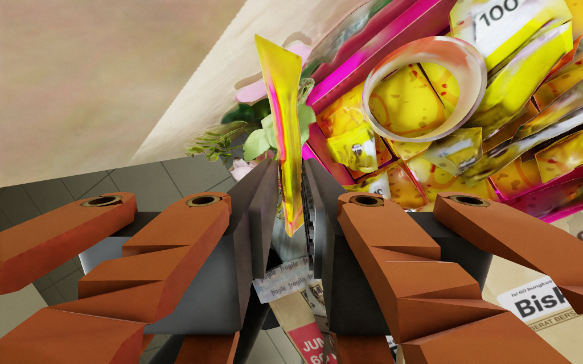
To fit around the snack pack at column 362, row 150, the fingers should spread 5 cm.
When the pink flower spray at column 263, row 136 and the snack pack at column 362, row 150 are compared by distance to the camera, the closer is the pink flower spray.
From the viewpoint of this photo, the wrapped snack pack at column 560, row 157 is 18 cm away.
